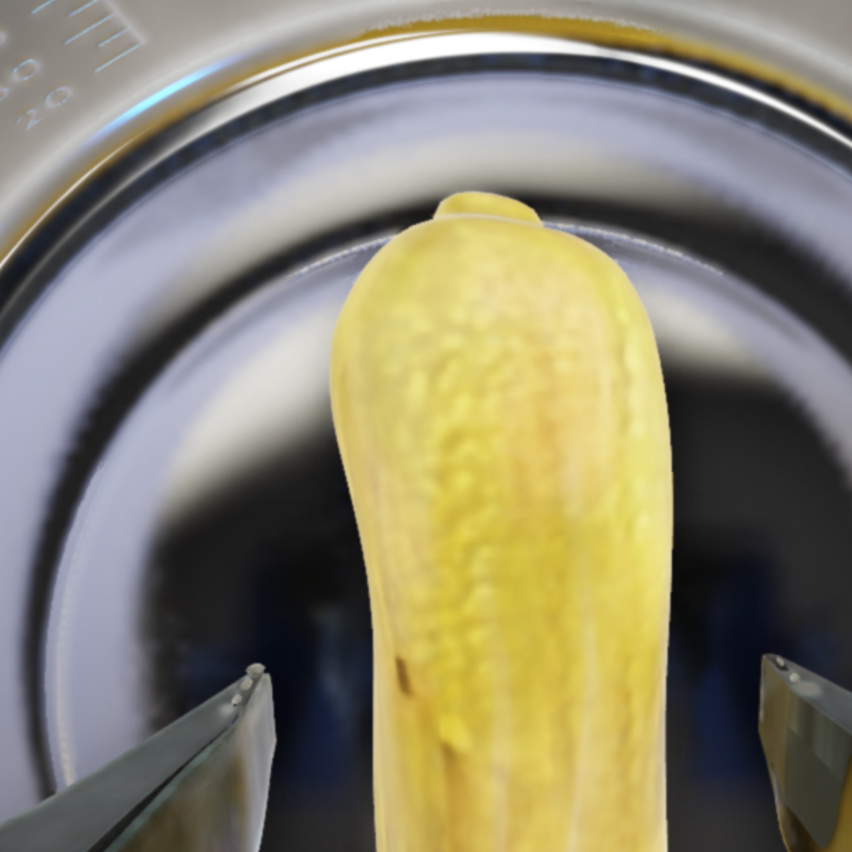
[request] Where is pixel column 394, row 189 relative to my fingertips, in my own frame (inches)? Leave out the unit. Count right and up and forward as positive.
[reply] -0.7, 2.4, 1.6
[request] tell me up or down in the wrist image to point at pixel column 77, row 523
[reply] up
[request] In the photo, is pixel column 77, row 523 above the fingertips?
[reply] yes
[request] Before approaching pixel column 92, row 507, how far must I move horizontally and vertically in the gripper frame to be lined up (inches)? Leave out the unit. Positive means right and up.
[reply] -2.4, 0.6
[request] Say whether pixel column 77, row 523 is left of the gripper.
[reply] yes
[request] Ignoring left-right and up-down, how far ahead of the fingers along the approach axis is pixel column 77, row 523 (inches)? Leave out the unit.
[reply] 1.1
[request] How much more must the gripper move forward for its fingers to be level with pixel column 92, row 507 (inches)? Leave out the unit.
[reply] 1.1
